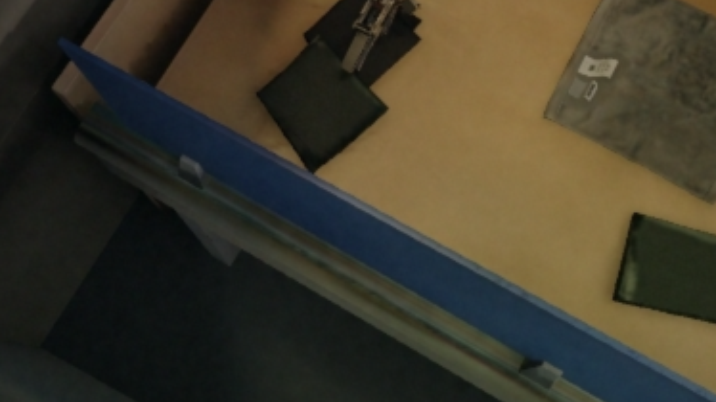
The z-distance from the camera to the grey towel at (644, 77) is 1.31 metres.
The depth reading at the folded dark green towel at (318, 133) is 1.25 metres.
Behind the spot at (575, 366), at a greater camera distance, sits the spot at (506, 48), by 0.32 metres.
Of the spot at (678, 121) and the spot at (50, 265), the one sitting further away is the spot at (50, 265).
